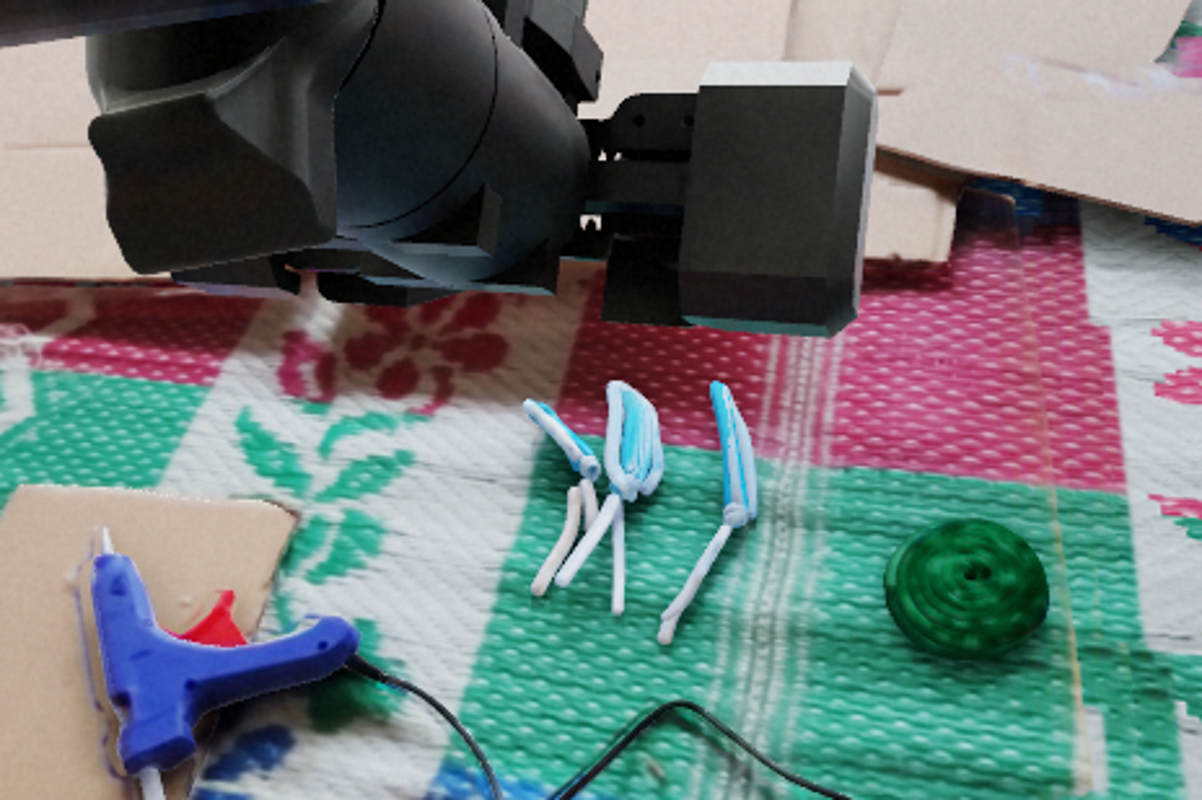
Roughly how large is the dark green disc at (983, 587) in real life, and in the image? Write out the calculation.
Physical span ≈ 6.7 cm
Edges: (883, 587), (1048, 587)
Apparent span = 1048 − 883 = 165 px
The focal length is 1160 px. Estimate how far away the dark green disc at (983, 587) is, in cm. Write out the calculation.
Distance from the camera = focal length × physical span ÷ apparent span = 1160 × 6.7 ÷ 165 = 47.1 cm
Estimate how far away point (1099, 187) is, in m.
0.61
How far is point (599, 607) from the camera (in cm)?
52.7
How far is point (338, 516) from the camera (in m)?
0.58
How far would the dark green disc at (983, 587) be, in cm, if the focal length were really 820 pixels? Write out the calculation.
Distance from the camera = focal length × physical span ÷ apparent span = 820 × 6.7 ÷ 165 = 33.3 cm
